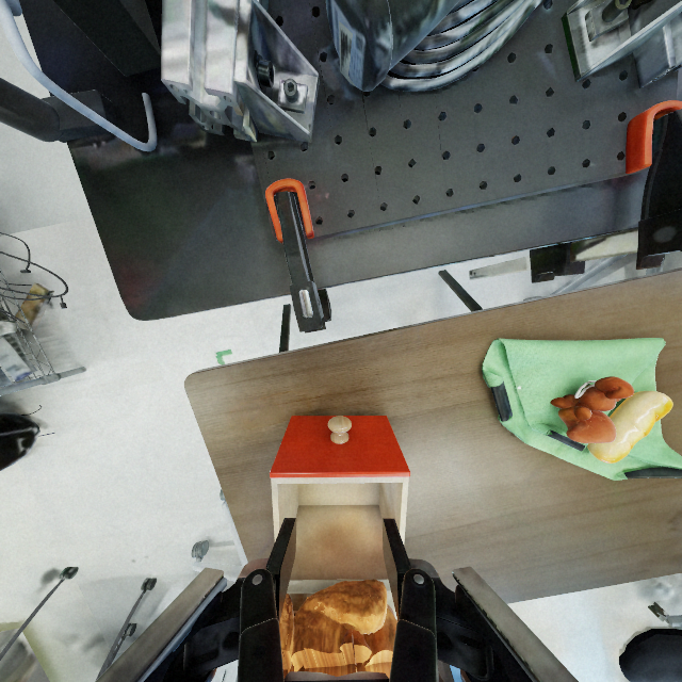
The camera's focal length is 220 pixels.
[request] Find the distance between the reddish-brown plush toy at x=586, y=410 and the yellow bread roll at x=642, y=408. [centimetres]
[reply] Straight line: 9.4 centimetres.
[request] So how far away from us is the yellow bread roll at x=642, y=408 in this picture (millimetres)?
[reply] Close to 253 millimetres.
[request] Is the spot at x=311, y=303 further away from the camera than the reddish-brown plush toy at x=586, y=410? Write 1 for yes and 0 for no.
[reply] 0
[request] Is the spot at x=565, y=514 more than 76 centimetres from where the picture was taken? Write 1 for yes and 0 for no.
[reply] 0
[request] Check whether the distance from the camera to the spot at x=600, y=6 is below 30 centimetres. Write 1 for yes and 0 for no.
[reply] 1
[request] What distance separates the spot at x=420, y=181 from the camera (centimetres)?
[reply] Approximately 16.8 centimetres.
